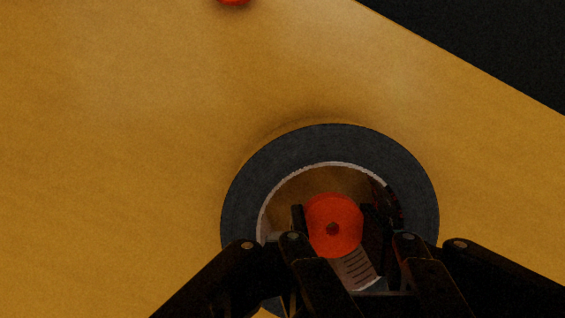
What's the depth to the dark tape roll seen at [336, 140]? Give it in inches. Answer in a sentence.
Seen from the camera, the dark tape roll seen at [336, 140] lies at a depth of 5.8 inches.
Based on this photo, what's the distance between the dark tape roll seen at [336, 140] and the spot at pixel [143, 126]? Give it in inches. Answer in a sentence.
The 3D distance between the dark tape roll seen at [336, 140] and the spot at pixel [143, 126] comes to 5.0 inches.
For the spot at pixel [442, 41] and the spot at pixel [273, 215], how much farther from the camera is the first? Give it in inches. Answer in a sentence.
Relative to the spot at pixel [273, 215], the spot at pixel [442, 41] is further back by 38.3 inches.
How far does the spot at pixel [263, 129] lie from the point of view of this shot? Give it in inches. Answer in a sentence.
The depth of the spot at pixel [263, 129] is 7.7 inches.
Tell me which of the spot at pixel [528, 314] and the spot at pixel [391, 106] is more distant from the lens. Answer in a sentence.
Of the spot at pixel [528, 314] and the spot at pixel [391, 106], the more distant from the viewpoint is the spot at pixel [391, 106].
Which sits in front relative to the camera, the spot at pixel [143, 126] or the spot at pixel [301, 168]? Answer in a sentence.
Between the spot at pixel [143, 126] and the spot at pixel [301, 168], the one that comes first in depth is the spot at pixel [301, 168].
